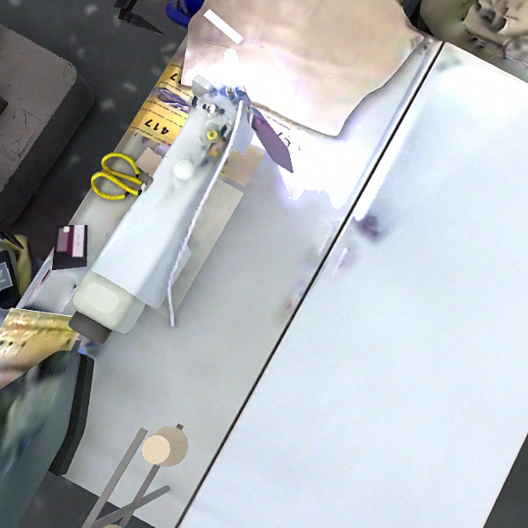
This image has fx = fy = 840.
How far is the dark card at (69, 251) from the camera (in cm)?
179.7
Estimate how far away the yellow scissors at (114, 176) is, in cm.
172.8
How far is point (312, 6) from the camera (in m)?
1.88
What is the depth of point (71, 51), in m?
2.65
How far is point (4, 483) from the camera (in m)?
1.57
